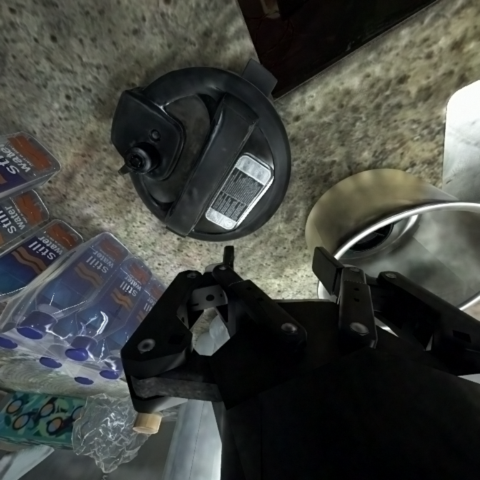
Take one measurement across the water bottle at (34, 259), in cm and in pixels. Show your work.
Physical span ≈ 6.2 cm
Opposite edges: (22, 240), (44, 275)
Span in the image = √((44 - 22)² + (275 - 240)²) = 41 px
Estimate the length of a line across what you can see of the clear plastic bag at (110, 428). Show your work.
Physical span ≈ 16.4 cm
Opposite edges: (80, 409), (139, 448)
Span in the image = √((139 - 80)² + (448 - 409)²) = 71 px
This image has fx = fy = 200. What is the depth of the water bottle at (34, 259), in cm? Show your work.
Depth = focal length · physical span / span in the image = 200 · 6.2 / 41 = 30.2 cm
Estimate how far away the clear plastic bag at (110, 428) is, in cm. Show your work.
Depth = focal length · physical span / span in the image = 200 · 16.4 / 71 = 46.2 cm
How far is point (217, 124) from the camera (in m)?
0.197
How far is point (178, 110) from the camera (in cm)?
22.3
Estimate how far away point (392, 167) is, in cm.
28.9
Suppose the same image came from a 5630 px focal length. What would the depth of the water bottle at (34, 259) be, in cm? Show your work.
Depth = focal length · physical span / span in the image = 5630 · 6.2 / 41 = 851.4 cm
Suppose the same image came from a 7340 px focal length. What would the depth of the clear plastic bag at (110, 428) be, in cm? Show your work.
Depth = focal length · physical span / span in the image = 7340 · 16.4 / 71 = 1695.4 cm
